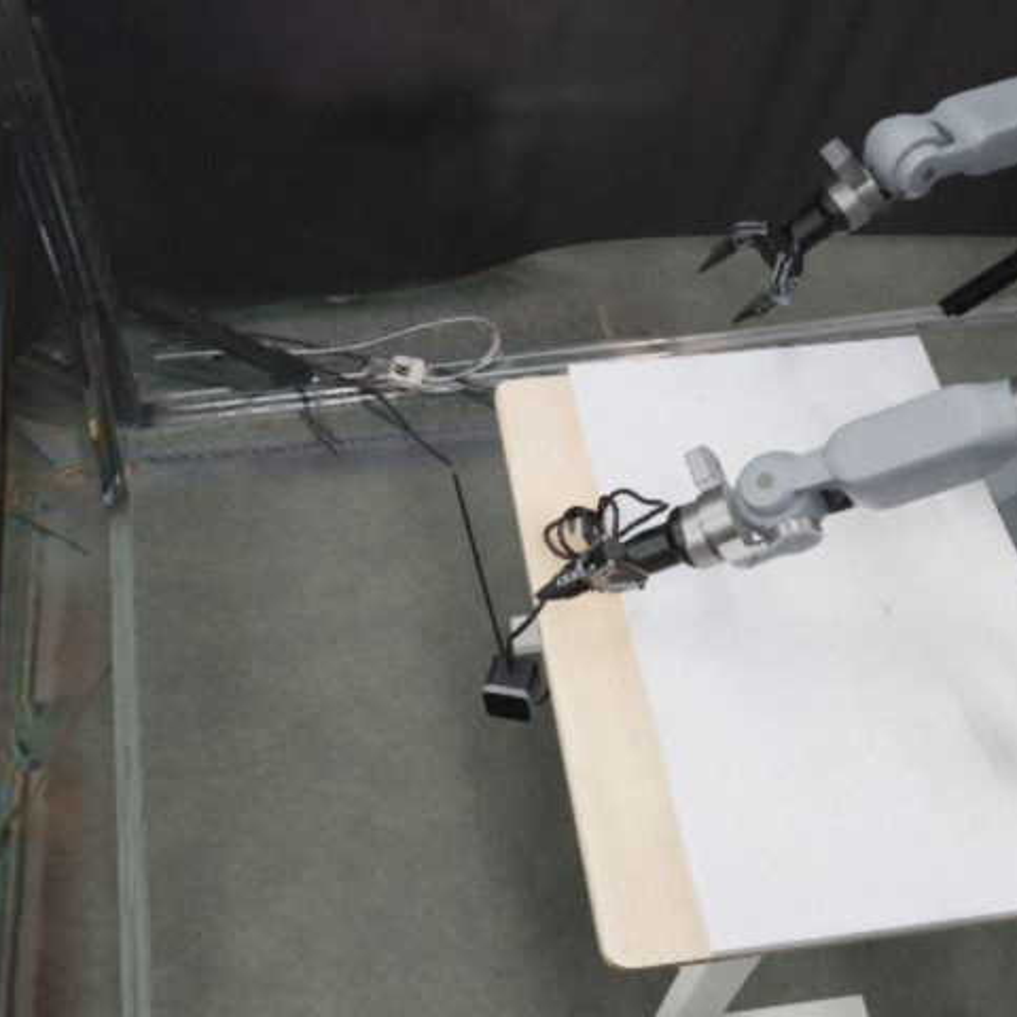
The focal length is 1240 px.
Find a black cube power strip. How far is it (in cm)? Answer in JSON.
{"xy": [505, 698], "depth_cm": 154.9}
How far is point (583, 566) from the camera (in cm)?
138.1
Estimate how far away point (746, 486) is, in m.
1.28
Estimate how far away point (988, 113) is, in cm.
156.0
